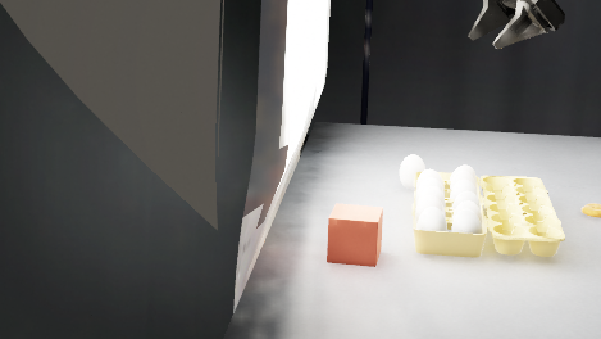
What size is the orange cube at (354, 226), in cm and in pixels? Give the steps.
Physical size ≈ 7.5 cm
Edges: (353, 264), (356, 205)
Apparent size = sqrt((356 - 353)^2 + (264 - 205)^2) = 59 px
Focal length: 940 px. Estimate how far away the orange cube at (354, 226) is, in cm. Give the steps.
Distance from the camera = focal length * physical size / apparent size = 940 * 7.5 / 59 = 119.5 cm
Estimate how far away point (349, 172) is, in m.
1.528
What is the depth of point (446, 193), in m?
1.326
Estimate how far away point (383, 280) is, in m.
1.090
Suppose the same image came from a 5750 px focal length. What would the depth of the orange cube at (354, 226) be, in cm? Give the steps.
Distance from the camera = focal length * physical size / apparent size = 5750 * 7.5 / 59 = 730.9 cm
